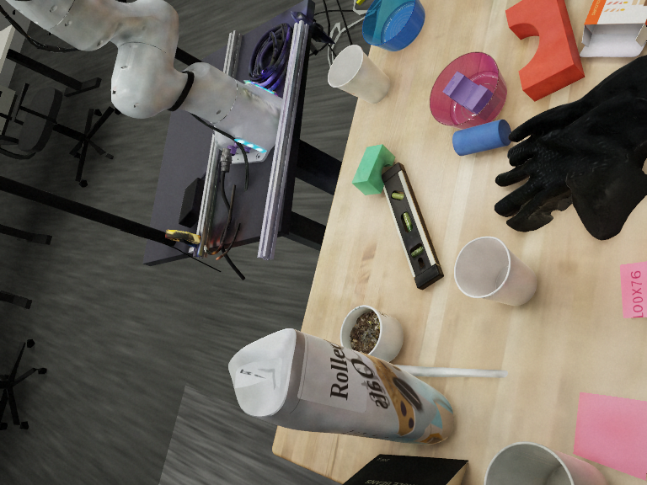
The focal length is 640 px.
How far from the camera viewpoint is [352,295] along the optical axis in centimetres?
104.4

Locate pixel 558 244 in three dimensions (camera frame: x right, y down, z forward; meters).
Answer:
(0.302, 0.003, 0.815)

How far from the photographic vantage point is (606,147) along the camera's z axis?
0.767 m

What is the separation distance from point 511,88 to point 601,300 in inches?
13.93

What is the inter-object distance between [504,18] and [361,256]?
0.436m

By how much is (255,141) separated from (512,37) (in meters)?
0.651

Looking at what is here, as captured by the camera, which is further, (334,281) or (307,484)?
(307,484)

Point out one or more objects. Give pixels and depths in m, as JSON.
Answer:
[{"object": "blue bowl", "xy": [399, 16], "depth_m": 1.166}, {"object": "red block", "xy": [551, 61], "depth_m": 0.862}, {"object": "black torpedo level", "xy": [415, 256], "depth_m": 0.962}, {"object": "white cup", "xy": [369, 86], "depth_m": 1.100}, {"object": "black glove", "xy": [590, 146], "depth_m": 0.777}]

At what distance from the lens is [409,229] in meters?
0.981

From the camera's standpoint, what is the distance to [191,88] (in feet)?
4.252

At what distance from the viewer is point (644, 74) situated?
77.3 centimetres

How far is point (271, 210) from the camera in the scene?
135.7 cm

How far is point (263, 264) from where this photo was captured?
9.541 ft

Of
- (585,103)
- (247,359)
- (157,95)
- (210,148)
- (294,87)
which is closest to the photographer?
(247,359)

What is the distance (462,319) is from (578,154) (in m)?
0.266

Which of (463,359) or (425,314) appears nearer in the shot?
(463,359)

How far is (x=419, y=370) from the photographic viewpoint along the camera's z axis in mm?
901

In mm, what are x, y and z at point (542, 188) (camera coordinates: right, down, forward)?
(284, -71, 826)
